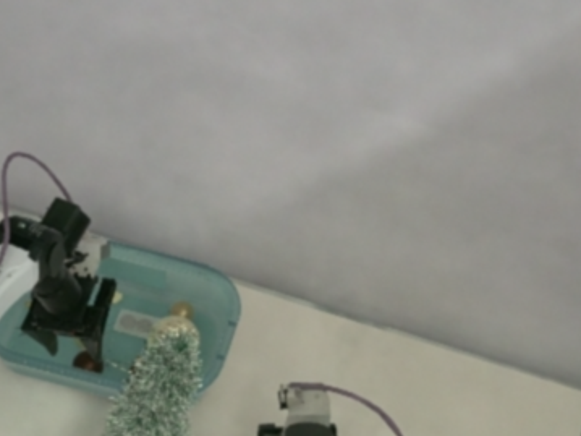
Question: If I'm looking through this camera, how far away is the spot at pixel 190,243?
Answer: Close to 2.19 m.

Question: Report the depth value at the spot at pixel 173,81.
Answer: The camera is 1.93 m from the spot at pixel 173,81.

Question: Is it the spot at pixel 122,229 or the spot at pixel 452,164 that's closer to the camera?
Answer: the spot at pixel 452,164

Question: Work out how far the spot at pixel 275,409 is from the camera's viewpoint.
Answer: The camera is 2.03 m from the spot at pixel 275,409.

Question: Compute the norm of the vector from the spot at pixel 173,81 to the spot at pixel 127,36.
Answer: Roughly 0.09 m in a straight line.

Question: please estimate depth for the spot at pixel 127,36
Answer: Around 1.90 m.

Question: What depth does the camera see the spot at pixel 118,60 at?
Answer: Roughly 1.94 m.

